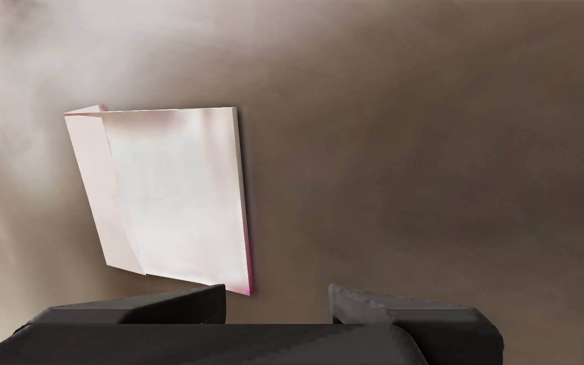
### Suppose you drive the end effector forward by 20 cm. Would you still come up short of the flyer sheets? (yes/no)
no

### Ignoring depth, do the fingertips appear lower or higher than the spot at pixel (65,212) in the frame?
lower

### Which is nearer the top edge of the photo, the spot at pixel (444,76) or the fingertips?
the spot at pixel (444,76)

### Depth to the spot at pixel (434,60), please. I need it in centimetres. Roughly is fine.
14 cm

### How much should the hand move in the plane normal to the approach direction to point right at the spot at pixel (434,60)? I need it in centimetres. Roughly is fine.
right: 6 cm; up: 9 cm

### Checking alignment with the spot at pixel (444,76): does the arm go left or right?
right

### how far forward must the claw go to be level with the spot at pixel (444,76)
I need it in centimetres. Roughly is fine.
1 cm

